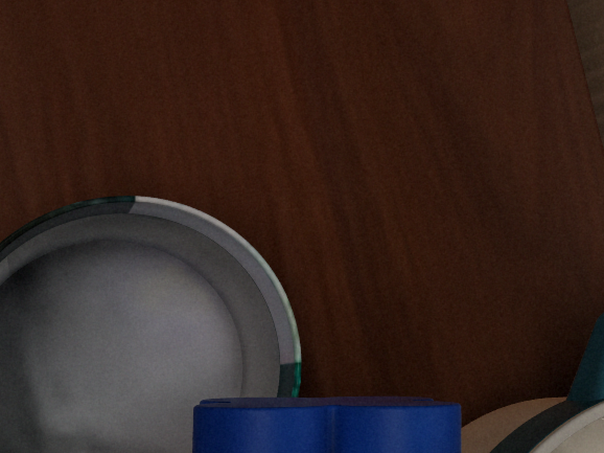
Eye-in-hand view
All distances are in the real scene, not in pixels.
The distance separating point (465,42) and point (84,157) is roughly 116 millimetres.
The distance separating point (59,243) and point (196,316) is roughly 37 millimetres.
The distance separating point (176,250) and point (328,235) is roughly 48 millimetres.
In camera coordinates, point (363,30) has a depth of 257 millimetres.
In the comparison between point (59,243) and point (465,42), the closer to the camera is point (59,243).
